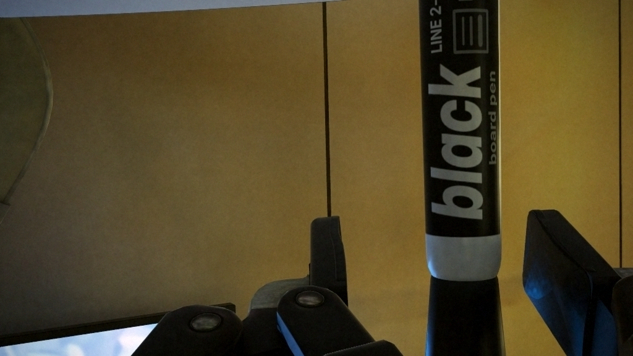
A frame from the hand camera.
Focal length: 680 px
(1) How distant is the black marker at [450, 127] from point [319, 211]?
A: 4.0 ft
B: 0.9 ft
C: 1.9 ft
Solution: A
(2) How distant is point [257, 204] from point [574, 202]?
A: 2.9 ft
B: 5.4 ft
Solution: A
(3) How distant is point [325, 209] from point [428, 272]?
A: 0.5 ft
B: 1.0 ft
Solution: B
(4) How distant is point [109, 22] from point [66, 125]?
A: 1.3 ft
B: 0.6 ft
C: 2.6 ft
Solution: B
(5) Can you tell if the black marker at [450, 127] is closer to the camera than point [319, 211]?
A: No
B: Yes
Solution: B
(6) Of the two, point [66, 125] and point [428, 272], which one is farther back?
A: point [66, 125]
B: point [428, 272]
Solution: B
(7) Camera-to-point [574, 202] range?
A: 5.7 ft
B: 2.7 ft
Solution: A
